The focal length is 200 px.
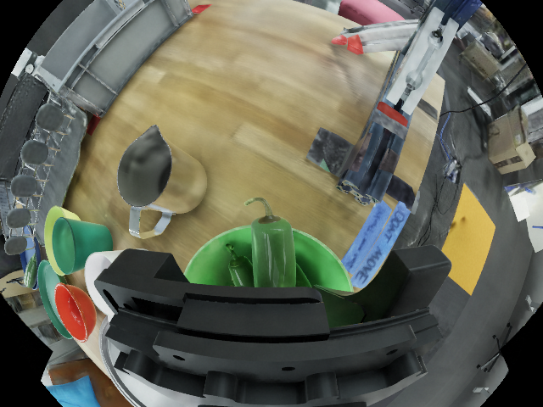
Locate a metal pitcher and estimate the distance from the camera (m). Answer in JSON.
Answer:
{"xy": [150, 158], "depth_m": 0.199}

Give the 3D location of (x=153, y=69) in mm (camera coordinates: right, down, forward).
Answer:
(-211, -241, 260)

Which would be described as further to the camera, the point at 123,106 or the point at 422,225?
the point at 422,225

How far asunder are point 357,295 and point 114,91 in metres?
0.450

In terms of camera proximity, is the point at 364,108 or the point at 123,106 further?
the point at 123,106

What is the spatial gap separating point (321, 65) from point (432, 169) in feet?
3.863

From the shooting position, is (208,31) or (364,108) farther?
(208,31)

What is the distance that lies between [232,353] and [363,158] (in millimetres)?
200

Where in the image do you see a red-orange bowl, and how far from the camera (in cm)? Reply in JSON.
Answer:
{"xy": [75, 313], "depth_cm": 21.0}

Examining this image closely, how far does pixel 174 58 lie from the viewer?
0.850 feet

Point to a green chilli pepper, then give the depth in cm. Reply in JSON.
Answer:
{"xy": [277, 264], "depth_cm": 13.2}

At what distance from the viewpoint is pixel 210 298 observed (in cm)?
3.7

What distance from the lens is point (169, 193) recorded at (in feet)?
0.524

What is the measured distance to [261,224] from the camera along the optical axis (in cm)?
13.5

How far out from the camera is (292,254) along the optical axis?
0.449ft

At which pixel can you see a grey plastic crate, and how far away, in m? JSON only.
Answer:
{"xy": [119, 46], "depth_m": 0.196}

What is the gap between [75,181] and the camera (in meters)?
0.251

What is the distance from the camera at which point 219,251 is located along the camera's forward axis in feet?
0.610

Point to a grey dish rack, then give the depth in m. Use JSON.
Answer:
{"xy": [61, 117], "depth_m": 0.170}

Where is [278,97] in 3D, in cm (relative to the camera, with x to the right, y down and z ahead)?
(1.0, -14.0, 24.2)

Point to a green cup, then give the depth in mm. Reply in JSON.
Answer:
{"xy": [89, 238], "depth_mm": 183}

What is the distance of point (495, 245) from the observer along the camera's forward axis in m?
0.879

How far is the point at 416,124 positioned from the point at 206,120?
30.4 cm
